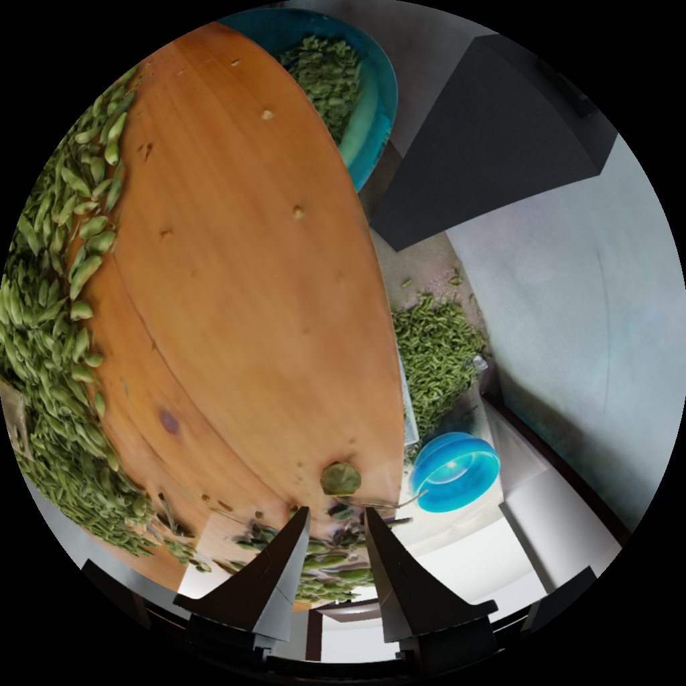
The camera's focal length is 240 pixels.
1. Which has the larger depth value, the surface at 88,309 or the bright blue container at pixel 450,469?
The bright blue container at pixel 450,469 is the more distant one.
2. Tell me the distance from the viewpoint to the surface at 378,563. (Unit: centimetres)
Roughly 6.4 cm from the viewpoint.
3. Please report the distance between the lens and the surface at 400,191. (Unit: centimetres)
The depth is 39.6 cm.
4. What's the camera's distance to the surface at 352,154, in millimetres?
That's 141 mm.
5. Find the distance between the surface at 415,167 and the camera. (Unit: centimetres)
I'd say 28.7 cm.
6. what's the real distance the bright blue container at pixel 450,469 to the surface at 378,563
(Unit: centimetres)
Roughly 112.8 cm.
